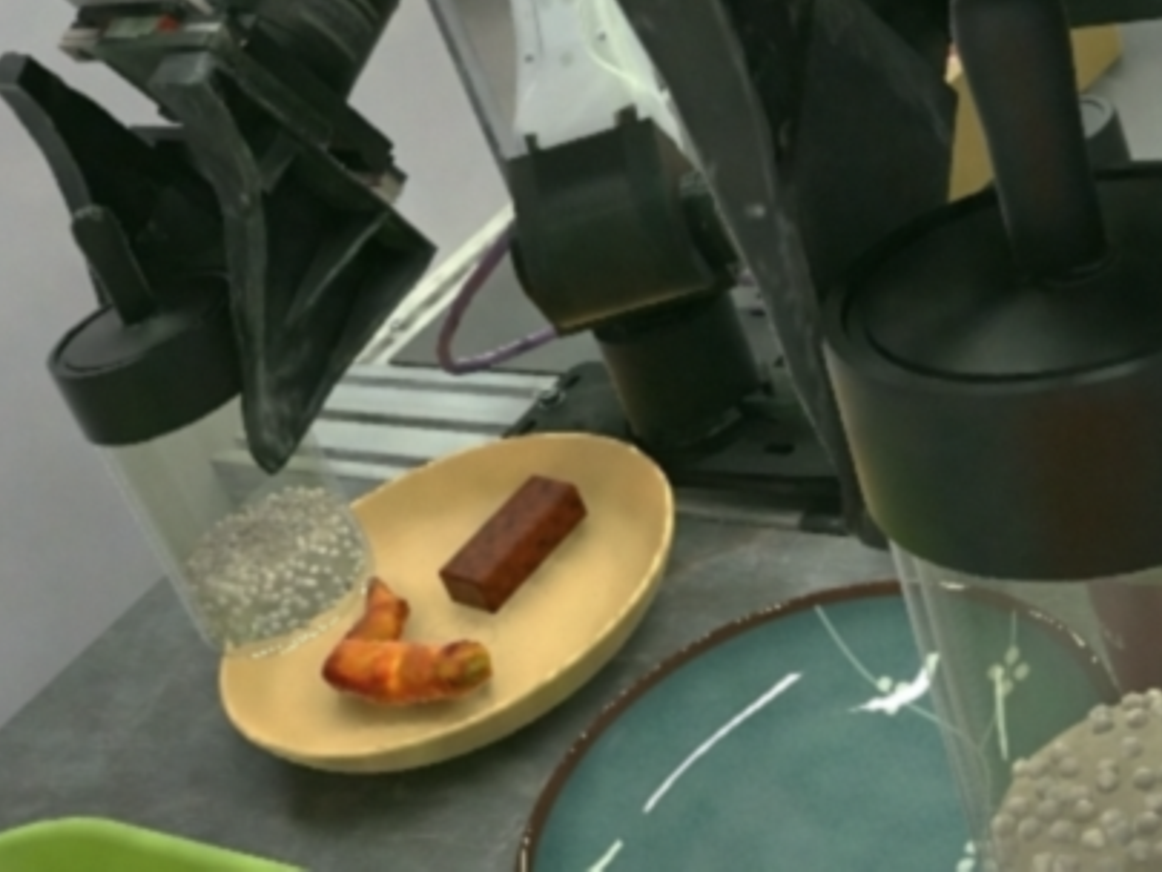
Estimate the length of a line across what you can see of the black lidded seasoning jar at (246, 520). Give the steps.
Actual size ≈ 5.7 cm
Opposite edges: (161, 563), (335, 476)
Size in pixels = √((335 − 161)² + (563 − 476)²) = 195 px
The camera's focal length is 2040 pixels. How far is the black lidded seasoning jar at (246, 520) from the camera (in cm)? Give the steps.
Distance = focal length × actual size / size in pixels = 2040 × 5.7 / 195 = 59.6 cm
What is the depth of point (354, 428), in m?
1.052
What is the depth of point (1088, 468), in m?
0.222
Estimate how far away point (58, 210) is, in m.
1.002
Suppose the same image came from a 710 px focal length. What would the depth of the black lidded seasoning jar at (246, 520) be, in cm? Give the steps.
Distance = focal length × actual size / size in pixels = 710 × 5.7 / 195 = 20.8 cm
